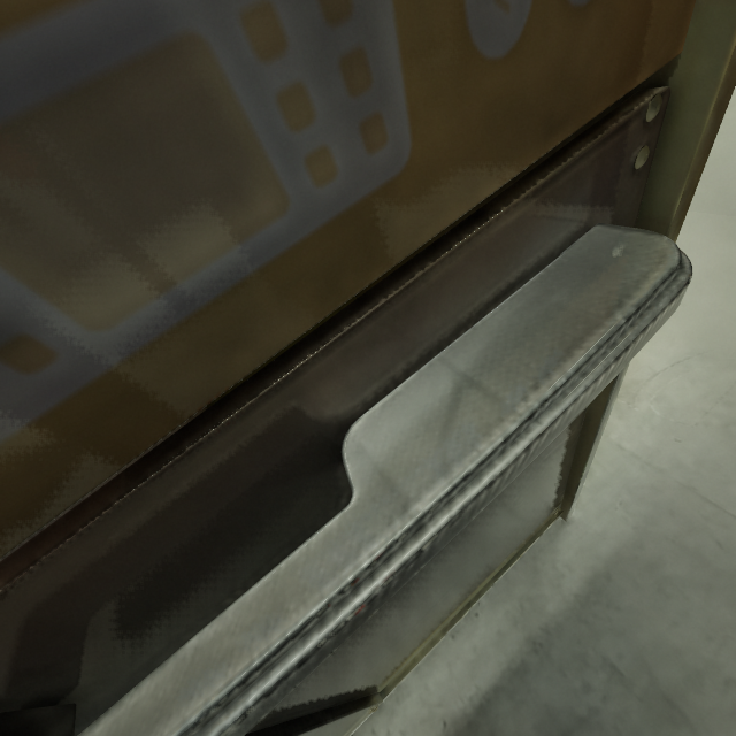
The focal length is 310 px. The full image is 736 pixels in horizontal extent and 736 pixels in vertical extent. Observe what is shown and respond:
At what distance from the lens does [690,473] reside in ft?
1.30

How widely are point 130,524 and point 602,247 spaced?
15.2cm

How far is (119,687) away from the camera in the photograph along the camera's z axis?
0.10 metres

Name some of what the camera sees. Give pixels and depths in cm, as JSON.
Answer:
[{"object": "grey panel", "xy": [399, 415], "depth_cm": 8.6}]

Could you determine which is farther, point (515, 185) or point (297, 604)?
point (515, 185)

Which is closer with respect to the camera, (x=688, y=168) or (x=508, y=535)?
(x=688, y=168)

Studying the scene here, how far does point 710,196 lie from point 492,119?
102.5 centimetres

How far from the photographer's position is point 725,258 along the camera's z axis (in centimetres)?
57.8

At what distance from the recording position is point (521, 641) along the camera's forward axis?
355 millimetres

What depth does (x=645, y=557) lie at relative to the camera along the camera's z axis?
363mm

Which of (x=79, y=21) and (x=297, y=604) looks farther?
(x=297, y=604)

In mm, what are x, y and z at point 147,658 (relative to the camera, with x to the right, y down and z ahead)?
(-69, 91, 97)

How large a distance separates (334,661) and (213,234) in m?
0.26

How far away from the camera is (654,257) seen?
8.9 centimetres

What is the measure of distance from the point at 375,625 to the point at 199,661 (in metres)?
0.19

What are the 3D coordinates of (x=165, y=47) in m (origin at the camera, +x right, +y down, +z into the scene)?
(-0.025, -0.039, 0.038)

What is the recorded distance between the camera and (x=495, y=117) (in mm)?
68

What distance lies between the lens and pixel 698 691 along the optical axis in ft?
0.96
